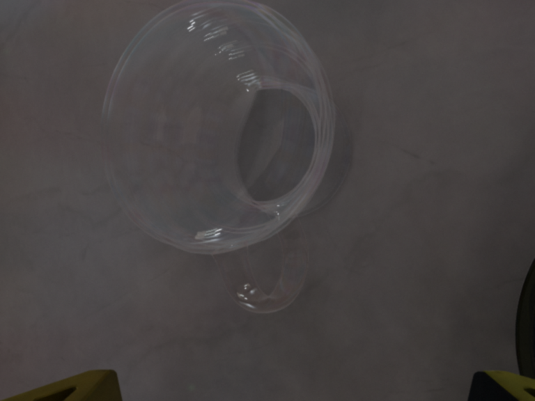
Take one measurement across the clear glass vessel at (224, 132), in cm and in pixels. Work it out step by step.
Physical span ≈ 12.3 cm
Edges: (123, 53), (320, 206)
Span in pixels = √((320 - 123)² + (206 - 53)²) = 249 px
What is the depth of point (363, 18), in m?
0.235
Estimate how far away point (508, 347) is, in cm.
19.2
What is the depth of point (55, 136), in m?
0.370
